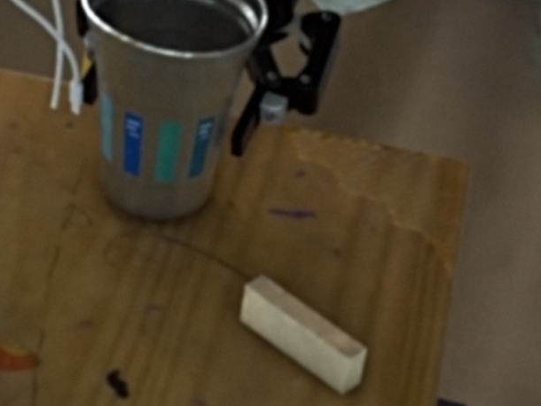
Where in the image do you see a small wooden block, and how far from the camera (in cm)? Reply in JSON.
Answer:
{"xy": [272, 304], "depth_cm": 109.6}

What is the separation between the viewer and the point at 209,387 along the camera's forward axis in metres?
1.076

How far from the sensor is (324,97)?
301.4cm

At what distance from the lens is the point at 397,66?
3.111 metres

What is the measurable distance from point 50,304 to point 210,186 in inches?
5.27

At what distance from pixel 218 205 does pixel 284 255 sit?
0.055 meters

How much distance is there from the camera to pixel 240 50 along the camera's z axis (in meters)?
1.112

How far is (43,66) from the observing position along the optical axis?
2956 mm

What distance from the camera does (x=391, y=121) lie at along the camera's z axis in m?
2.995

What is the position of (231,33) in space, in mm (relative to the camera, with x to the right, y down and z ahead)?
(-22, -95, 1166)

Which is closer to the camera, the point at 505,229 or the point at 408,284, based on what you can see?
the point at 408,284

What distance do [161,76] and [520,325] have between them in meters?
1.637

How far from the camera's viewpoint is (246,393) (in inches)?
42.38

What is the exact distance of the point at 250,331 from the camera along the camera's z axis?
111.5 centimetres

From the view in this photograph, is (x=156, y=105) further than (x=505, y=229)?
No

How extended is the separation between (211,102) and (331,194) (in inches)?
4.91

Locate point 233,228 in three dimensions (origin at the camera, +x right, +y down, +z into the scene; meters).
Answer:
(-0.021, 0.014, 1.182)

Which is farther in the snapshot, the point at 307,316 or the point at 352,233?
the point at 352,233

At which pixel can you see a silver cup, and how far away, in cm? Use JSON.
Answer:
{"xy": [188, 79], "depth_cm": 110.4}
